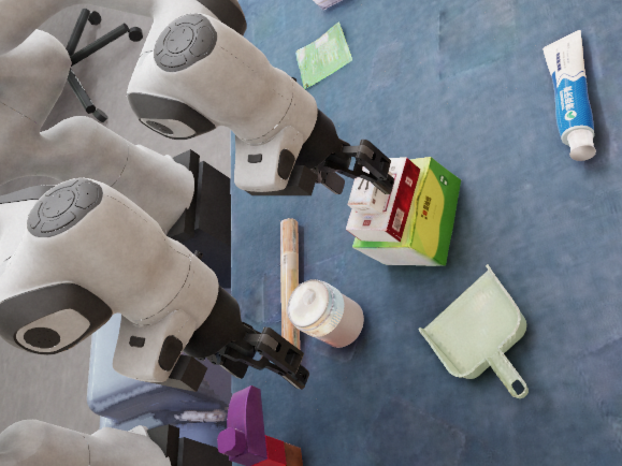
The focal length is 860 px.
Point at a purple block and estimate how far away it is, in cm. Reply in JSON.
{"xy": [247, 405], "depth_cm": 109.0}
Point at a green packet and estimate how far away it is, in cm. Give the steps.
Pixel: (312, 70)
Endpoints: (299, 70), (345, 41)
Size in pixels = √((345 − 299)² + (70 − 41)²) = 54 px
True size ≈ 9.8 cm
Depth = focal length × true size ÷ size in pixels = 860 × 9.8 ÷ 54 = 156.1 cm
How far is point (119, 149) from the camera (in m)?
1.382
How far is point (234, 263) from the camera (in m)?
1.374
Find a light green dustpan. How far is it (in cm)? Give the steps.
Pixel: (454, 335)
Endpoints: (449, 371), (524, 317)
Size in pixels = √((524 − 449)² + (371 − 317)²) = 92 px
True size ≈ 11.2 cm
Depth = focal length × true size ÷ size in pixels = 860 × 11.2 ÷ 92 = 104.7 cm
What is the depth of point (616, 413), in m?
0.926
